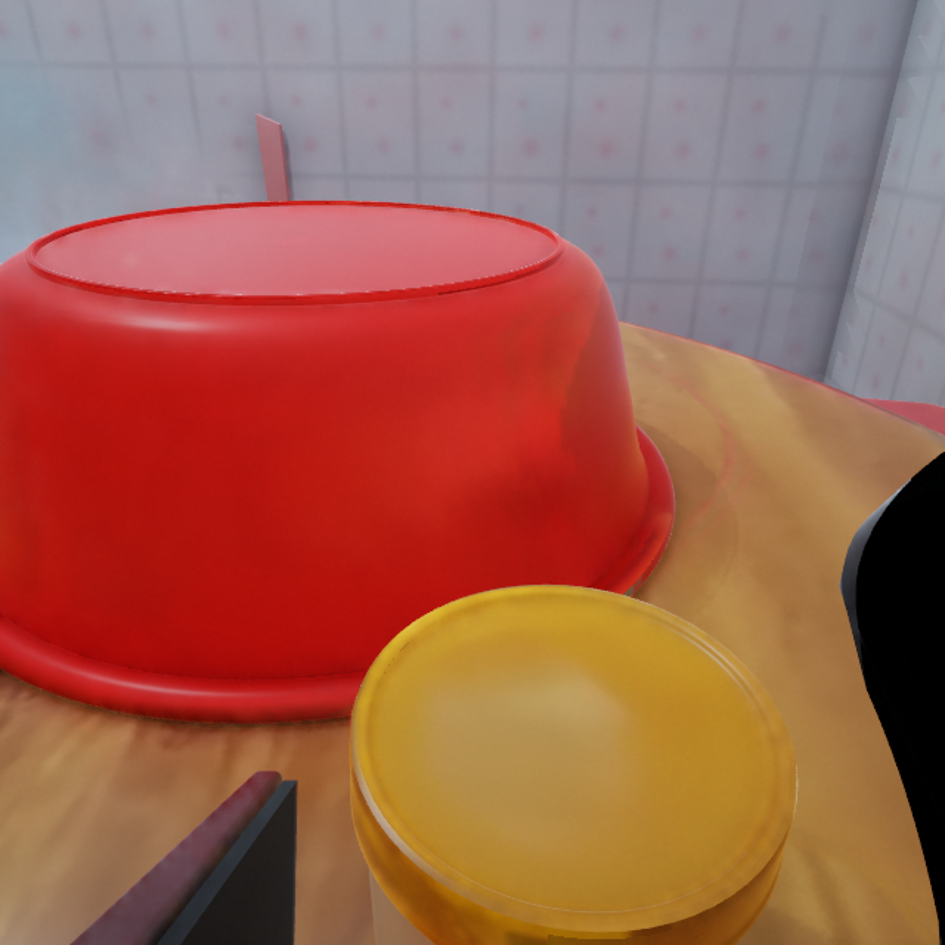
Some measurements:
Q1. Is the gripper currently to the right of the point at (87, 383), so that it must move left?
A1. yes

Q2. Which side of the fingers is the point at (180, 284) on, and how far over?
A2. left: 13.3 cm

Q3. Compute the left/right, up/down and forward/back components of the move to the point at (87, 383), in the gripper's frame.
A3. left: 15.4 cm, then up: 10.1 cm, then forward: 14.1 cm

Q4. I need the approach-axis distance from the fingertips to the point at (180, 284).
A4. 16.6 cm

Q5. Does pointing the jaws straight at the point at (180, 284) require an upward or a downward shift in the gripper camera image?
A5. up

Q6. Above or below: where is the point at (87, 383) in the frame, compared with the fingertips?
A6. above

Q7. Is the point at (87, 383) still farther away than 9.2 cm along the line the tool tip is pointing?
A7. yes

